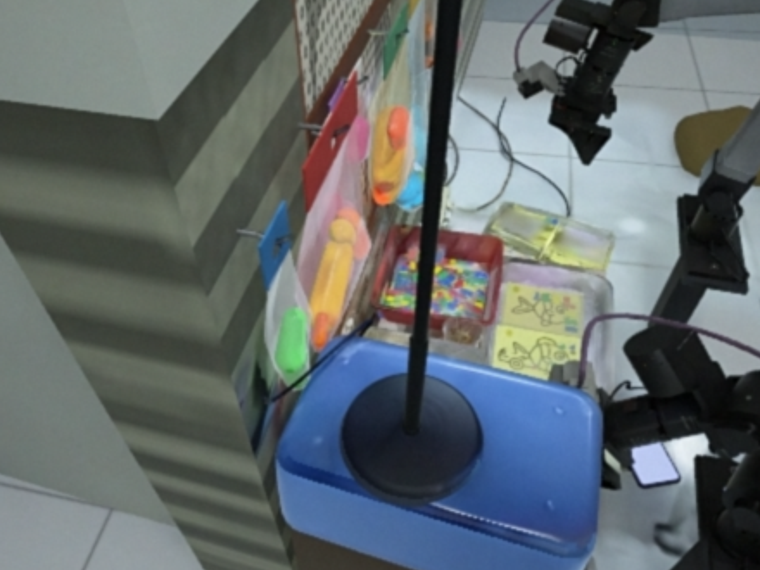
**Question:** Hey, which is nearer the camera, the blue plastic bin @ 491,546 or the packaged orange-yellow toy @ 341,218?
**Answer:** Pretty sure it's the blue plastic bin.

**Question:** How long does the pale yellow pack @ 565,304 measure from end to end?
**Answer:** Around 125 millimetres, longest side.

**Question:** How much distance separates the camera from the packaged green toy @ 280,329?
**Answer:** Close to 476 millimetres.

